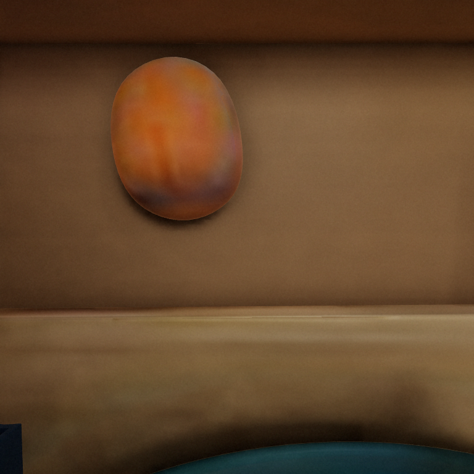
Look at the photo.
For the fingers to line up with the orange fruit @ (168, 133), the hand should shift 3.4 centimetres left.
Pointing the fingers straight at the surface at (409, 245) calls for a shift of 8.9 centimetres right and 1.3 centimetres up.
Aligning the claw with the surface at (77, 192) in the end effector's frame takes 9.3 centimetres left and 4.2 centimetres up.
The up/down move of the end effector in its own frame that lines it up with the orange fruit @ (168, 133) is 6.7 centimetres up.
To center on the surface at (141, 357), the arm must translate left.
Measured along the approach axis, the fingertips are short of the surface at (141, 357) by 2.2 centimetres.
Only counting the approach direction, the orange fruit @ (168, 133) is forward of the fingertip plane by 8.2 centimetres.
